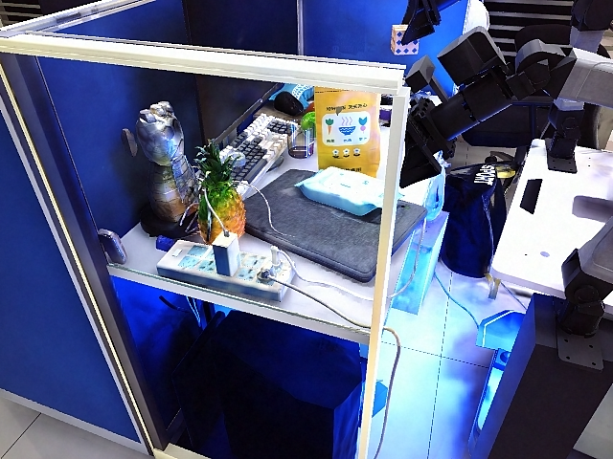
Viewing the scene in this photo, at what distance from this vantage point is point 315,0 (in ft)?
5.434

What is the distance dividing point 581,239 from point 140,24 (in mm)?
1027

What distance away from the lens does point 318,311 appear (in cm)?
83.8

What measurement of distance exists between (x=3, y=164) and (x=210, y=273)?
41.6 centimetres

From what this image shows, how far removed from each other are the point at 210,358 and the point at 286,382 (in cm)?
37.2

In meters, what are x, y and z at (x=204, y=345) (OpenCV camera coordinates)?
(-0.281, 0.321, 1.276)

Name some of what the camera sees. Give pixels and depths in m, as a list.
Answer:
- power strip [200,258]: 0.917 m
- drinking glass [303,144]: 1.284 m
- pineapple [230,213]: 0.940 m
- trophy [165,203]: 0.981 m

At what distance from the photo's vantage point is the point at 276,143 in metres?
1.299

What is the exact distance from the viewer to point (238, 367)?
1.109 m

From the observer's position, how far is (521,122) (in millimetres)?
2096

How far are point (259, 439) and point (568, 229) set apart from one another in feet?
2.995

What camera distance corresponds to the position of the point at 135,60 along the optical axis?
0.606 meters

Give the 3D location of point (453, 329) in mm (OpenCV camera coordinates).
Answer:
(558, 380, 1759)

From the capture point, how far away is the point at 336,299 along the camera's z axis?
33.91 inches

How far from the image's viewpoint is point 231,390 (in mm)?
1153

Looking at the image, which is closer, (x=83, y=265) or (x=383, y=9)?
(x=83, y=265)

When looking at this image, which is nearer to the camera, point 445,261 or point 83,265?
point 83,265

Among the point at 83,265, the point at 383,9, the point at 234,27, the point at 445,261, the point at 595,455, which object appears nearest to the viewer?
the point at 83,265
